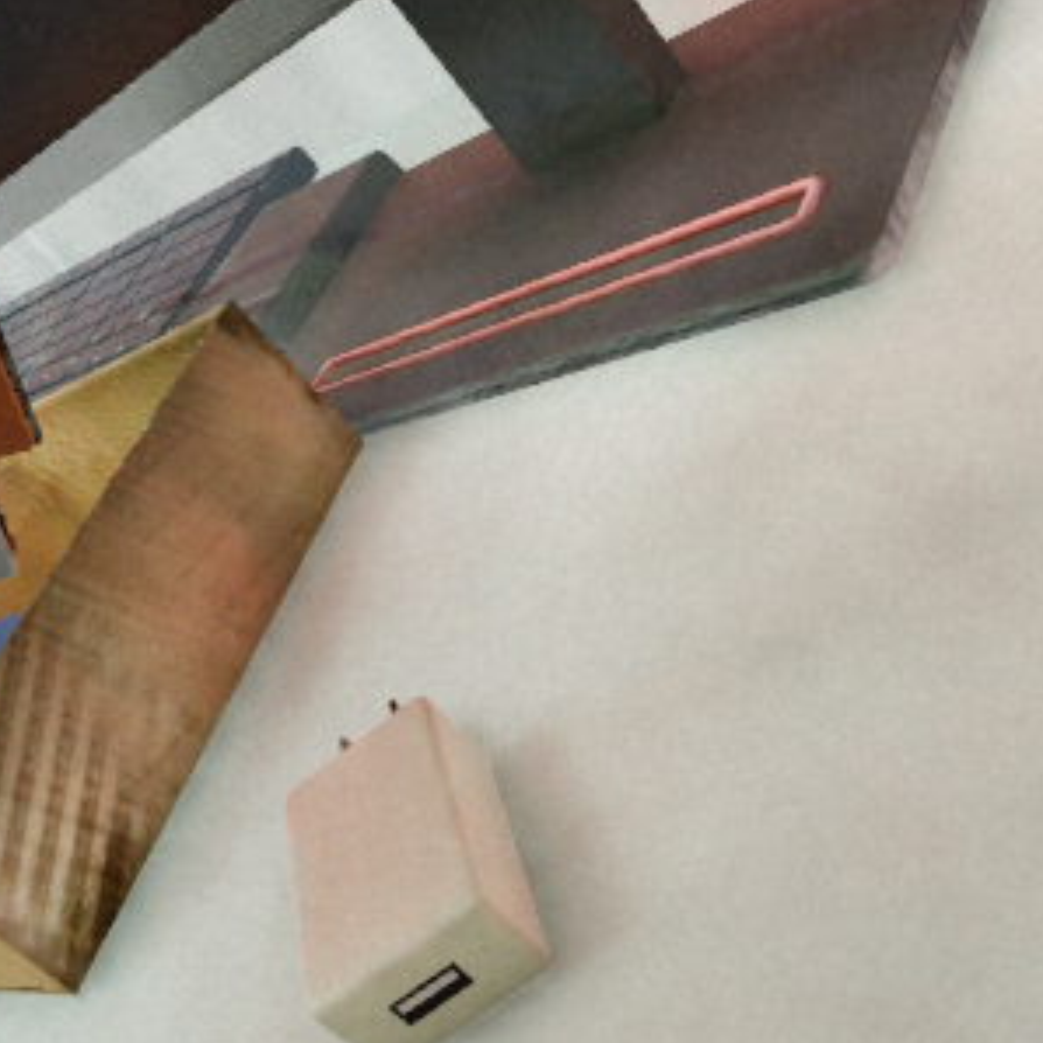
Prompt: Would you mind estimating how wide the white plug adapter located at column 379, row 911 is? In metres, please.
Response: 0.037

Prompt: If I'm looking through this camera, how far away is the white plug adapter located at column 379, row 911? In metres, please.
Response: 0.225

